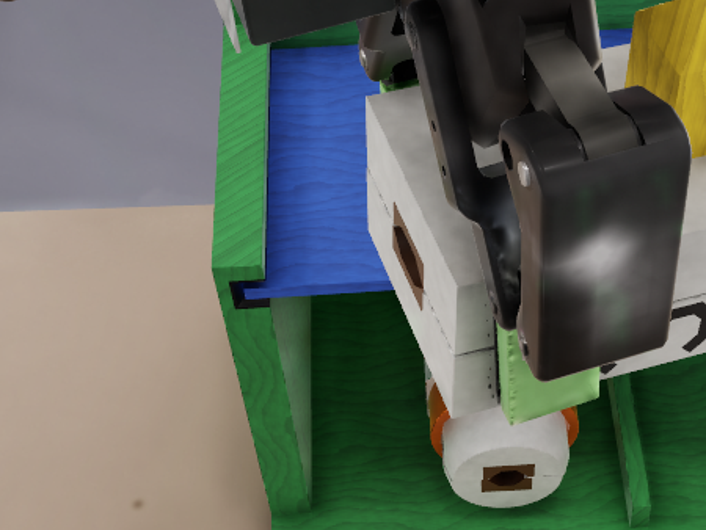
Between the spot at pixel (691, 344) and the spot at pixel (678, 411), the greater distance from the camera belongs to the spot at pixel (678, 411).
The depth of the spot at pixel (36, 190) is 209.2 cm.
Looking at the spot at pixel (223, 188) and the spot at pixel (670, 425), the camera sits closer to the spot at pixel (223, 188).
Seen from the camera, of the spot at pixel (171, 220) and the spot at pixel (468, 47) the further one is the spot at pixel (171, 220).
